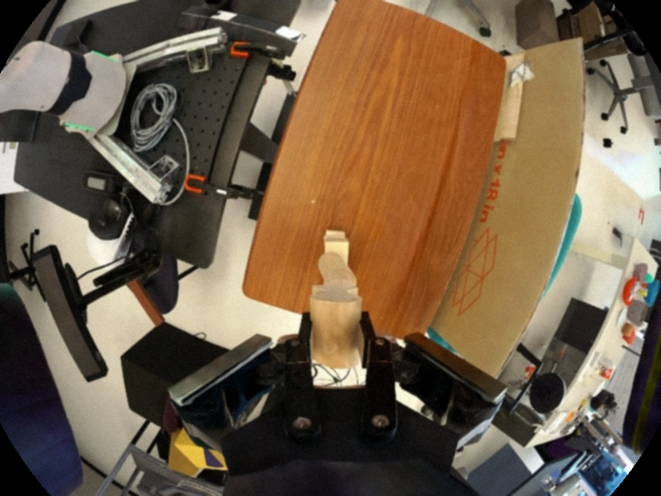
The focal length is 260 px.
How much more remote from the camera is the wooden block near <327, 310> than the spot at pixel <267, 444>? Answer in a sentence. Behind the spot at pixel <267, 444>, at a greater camera distance, sits the wooden block near <327, 310>, by 82 mm.
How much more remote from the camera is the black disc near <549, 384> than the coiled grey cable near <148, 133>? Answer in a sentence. Behind the coiled grey cable near <148, 133>, at a greater camera distance, sits the black disc near <549, 384>, by 313 mm.
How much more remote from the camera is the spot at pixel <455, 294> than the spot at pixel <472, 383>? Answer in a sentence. Behind the spot at pixel <472, 383>, at a greater camera distance, sits the spot at pixel <455, 294>, by 336 mm.
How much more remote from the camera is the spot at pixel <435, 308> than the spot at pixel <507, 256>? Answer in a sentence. Behind the spot at pixel <507, 256>, at a greater camera distance, sits the spot at pixel <435, 308>, by 97 mm.
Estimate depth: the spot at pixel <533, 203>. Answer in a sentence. The depth of the spot at pixel <533, 203> is 298 mm.
